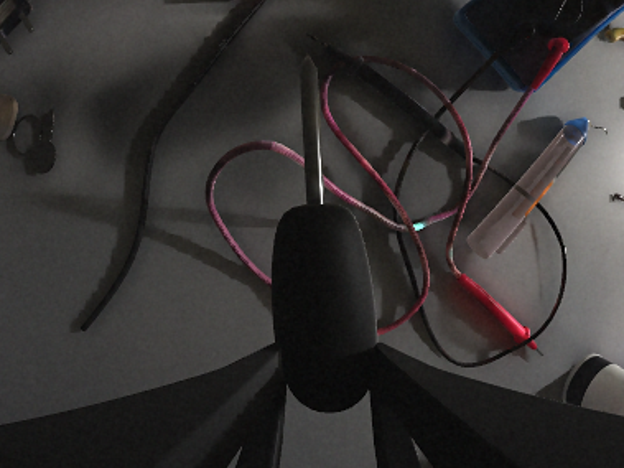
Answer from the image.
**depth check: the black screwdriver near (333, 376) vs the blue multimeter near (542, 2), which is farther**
The blue multimeter

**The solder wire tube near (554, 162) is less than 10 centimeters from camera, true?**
No

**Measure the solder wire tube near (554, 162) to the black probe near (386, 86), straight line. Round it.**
Approx. 12 centimeters

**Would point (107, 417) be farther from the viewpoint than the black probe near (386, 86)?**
No

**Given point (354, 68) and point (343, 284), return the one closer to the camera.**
Point (343, 284)

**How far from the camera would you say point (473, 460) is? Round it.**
Approx. 3 centimeters

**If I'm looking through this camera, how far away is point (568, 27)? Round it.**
Approx. 15 centimeters

